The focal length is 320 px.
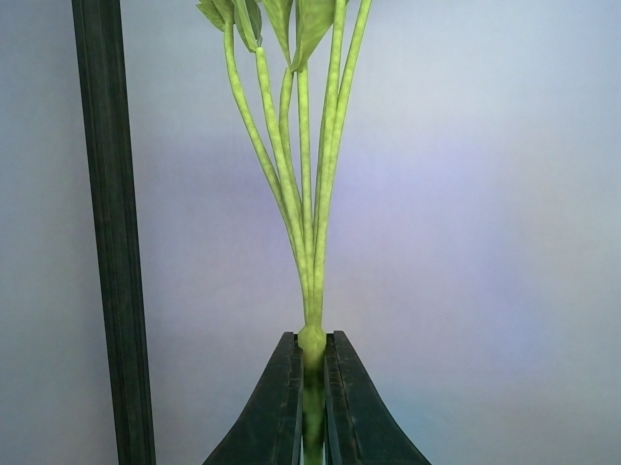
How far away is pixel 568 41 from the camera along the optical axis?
0.927 ft

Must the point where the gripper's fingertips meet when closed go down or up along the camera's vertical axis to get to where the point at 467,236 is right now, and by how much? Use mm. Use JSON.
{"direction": "up", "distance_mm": 30}

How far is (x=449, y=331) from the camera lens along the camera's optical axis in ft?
1.11

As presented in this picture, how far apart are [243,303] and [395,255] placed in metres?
0.18

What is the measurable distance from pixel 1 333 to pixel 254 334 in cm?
21.6

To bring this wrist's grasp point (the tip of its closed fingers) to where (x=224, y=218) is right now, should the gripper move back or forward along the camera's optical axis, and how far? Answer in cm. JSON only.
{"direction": "forward", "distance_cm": 25.5}

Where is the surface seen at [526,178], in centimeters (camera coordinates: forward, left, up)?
(30.5, -20.9, 5.2)

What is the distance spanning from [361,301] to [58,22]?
0.39 metres

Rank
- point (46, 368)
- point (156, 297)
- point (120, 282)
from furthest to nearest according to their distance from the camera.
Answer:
1. point (156, 297)
2. point (120, 282)
3. point (46, 368)

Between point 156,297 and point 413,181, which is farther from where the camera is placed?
point 156,297

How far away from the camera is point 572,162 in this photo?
29.8cm

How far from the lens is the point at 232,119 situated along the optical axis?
326mm

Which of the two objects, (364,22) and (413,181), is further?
(413,181)

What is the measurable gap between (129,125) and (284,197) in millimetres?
338

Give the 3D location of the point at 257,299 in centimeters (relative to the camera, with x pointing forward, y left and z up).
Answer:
(35.6, 6.0, -7.6)

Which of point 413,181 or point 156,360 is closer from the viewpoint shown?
point 413,181

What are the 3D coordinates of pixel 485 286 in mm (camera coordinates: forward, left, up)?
(326, -181, -55)

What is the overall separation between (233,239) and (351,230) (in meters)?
0.13

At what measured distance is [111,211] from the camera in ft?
1.07

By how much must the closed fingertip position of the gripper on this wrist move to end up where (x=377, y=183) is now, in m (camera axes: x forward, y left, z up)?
(0.232, -0.067, 0.083)

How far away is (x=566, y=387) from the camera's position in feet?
1.10

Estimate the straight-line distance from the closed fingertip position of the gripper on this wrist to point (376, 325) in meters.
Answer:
0.28

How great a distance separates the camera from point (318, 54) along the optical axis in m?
0.31

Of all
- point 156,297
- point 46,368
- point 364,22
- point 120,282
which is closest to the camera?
point 364,22

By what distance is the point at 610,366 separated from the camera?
32.6 cm

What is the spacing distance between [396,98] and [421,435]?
0.37 metres

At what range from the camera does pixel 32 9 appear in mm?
262
